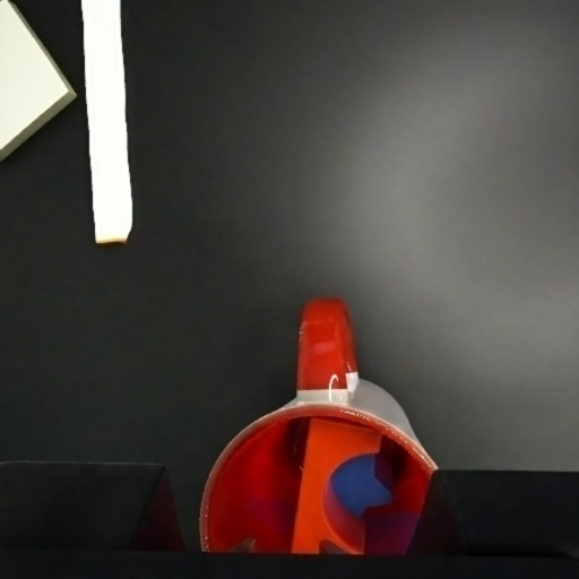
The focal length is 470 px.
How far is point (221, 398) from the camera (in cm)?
28.2
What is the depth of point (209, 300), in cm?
28.4
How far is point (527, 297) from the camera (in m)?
0.251
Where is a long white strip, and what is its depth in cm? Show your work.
Pixel: (105, 65)
Opposite edges: (88, 123), (125, 120)
Span in the image = √((125 - 88)² + (123 - 120)²) = 37 px
Actual span ≈ 2.3 cm
Distance = focal length × actual span / span in the image = 470 × 2.3 / 37 = 29.2 cm
